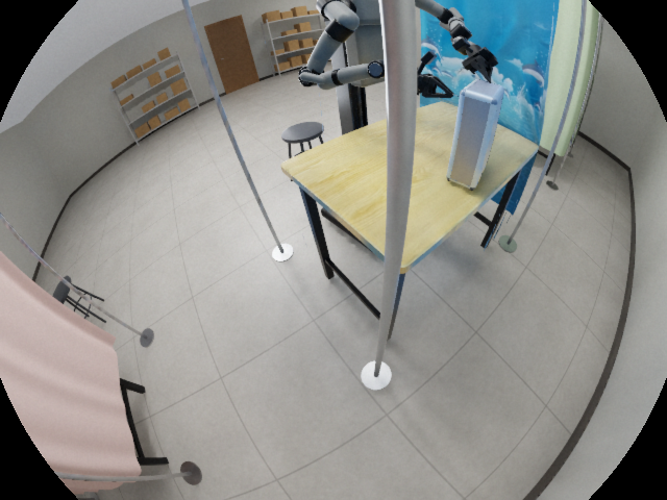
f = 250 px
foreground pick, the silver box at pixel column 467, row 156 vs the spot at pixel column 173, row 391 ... silver box at pixel column 467, row 156
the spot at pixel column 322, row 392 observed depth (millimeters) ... 1004
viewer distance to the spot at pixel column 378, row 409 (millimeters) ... 920
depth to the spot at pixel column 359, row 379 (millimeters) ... 1021
